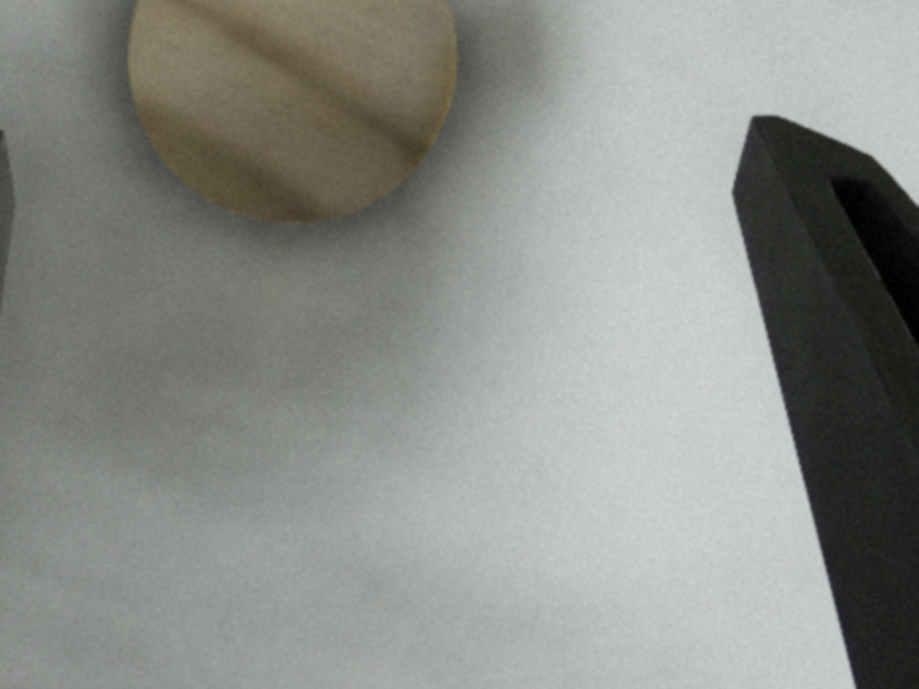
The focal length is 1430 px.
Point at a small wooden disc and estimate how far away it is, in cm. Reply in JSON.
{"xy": [274, 65], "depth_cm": 13.6}
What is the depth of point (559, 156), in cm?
15.9
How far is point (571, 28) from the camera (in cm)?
15.6
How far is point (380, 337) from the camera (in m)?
0.16
